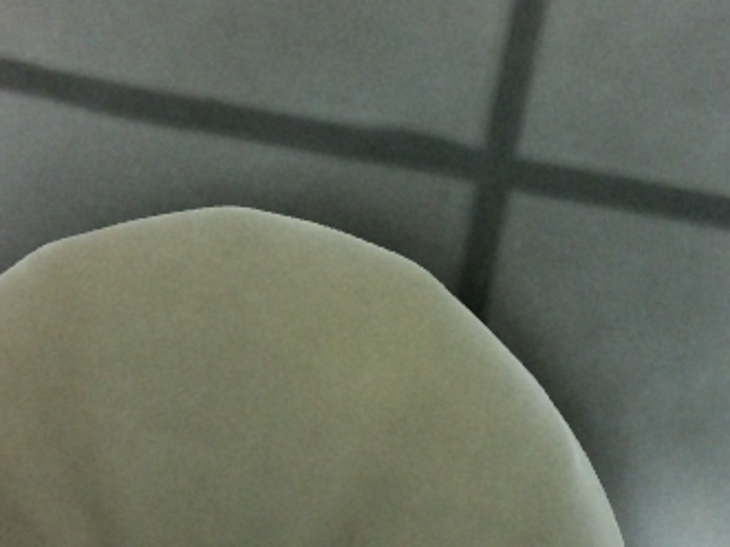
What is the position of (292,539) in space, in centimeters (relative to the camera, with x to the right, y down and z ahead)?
(-0.3, 1.2, 7.5)

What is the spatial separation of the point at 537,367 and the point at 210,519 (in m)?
0.044

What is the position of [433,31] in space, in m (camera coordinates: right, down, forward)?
(0.005, -0.017, 0.115)

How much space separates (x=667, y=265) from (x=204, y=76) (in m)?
0.035

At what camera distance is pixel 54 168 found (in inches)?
4.52

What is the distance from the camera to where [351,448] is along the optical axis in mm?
77

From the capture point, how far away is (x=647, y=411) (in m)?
0.113

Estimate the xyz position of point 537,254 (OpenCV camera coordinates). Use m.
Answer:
(0.012, -0.001, 0.114)

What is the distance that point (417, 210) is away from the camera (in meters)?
0.114

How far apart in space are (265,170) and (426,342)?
3.4cm

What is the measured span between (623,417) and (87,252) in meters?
0.043

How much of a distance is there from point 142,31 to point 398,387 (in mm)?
45

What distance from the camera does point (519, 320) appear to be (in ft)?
0.373

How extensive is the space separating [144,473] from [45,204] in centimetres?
4.3

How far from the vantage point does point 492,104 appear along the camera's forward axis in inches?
4.51

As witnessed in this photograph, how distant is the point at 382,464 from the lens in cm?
7.8

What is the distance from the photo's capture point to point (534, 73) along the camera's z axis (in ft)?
0.376

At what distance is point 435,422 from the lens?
8.1 cm
